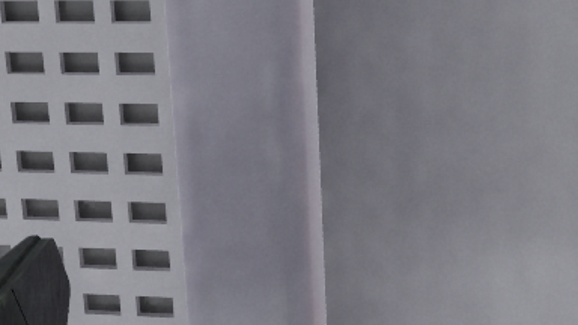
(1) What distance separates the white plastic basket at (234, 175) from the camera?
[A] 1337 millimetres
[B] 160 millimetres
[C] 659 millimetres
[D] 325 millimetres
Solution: B
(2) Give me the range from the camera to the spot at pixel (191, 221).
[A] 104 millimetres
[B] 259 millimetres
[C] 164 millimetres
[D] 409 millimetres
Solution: C
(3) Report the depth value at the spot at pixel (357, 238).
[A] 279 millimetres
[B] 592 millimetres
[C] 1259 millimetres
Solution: A
